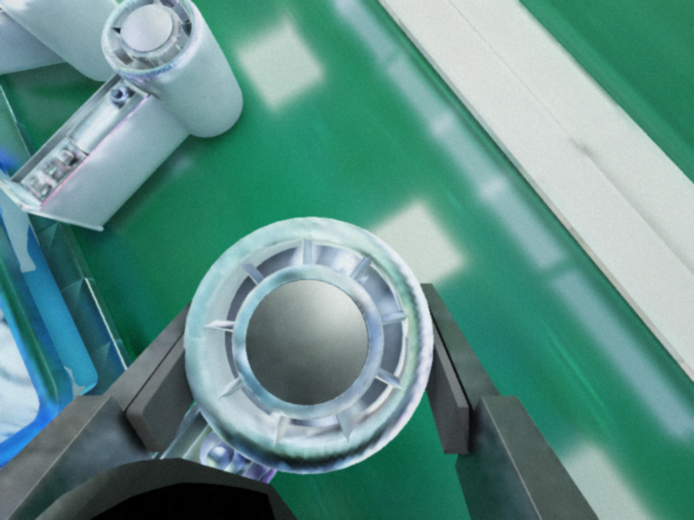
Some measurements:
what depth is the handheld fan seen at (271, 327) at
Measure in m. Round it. 0.06 m
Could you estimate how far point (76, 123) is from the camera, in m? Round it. 0.17 m
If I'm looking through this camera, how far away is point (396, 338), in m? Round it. 0.07 m
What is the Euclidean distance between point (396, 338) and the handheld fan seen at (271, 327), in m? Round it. 0.03 m
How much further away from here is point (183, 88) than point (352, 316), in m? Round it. 0.10 m
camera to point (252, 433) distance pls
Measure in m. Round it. 0.06 m
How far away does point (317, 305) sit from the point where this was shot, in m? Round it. 0.06 m
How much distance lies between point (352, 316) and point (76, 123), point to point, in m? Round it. 0.22 m
